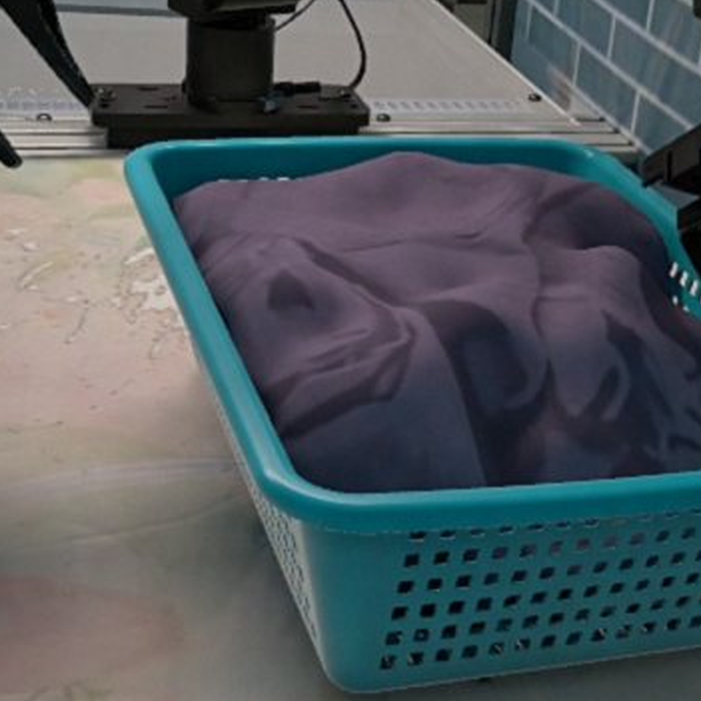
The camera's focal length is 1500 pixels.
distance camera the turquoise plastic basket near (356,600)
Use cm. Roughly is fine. 51 centimetres
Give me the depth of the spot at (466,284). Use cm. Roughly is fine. 64 centimetres
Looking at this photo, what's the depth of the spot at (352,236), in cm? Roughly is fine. 67 centimetres
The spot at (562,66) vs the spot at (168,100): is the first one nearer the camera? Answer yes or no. no
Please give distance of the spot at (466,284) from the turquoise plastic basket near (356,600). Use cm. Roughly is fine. 18 centimetres
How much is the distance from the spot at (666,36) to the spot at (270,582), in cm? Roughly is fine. 64 centimetres
